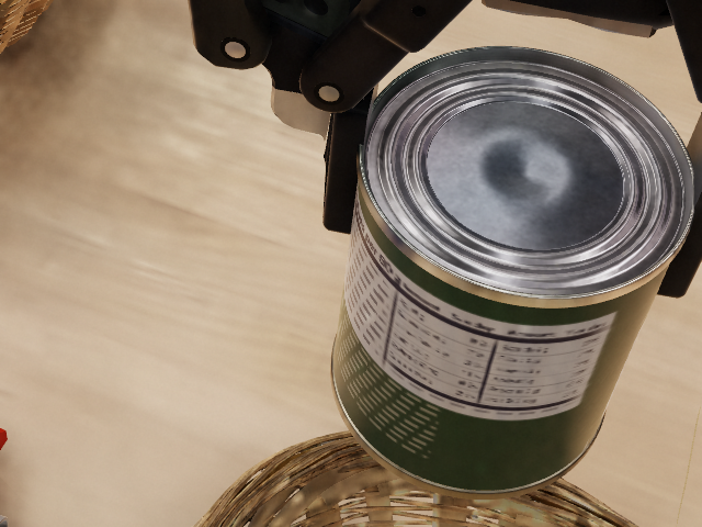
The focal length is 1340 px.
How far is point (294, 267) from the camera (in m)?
0.459
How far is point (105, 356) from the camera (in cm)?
43.0
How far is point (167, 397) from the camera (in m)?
0.423
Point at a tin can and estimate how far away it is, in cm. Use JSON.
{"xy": [486, 356], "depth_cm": 25.9}
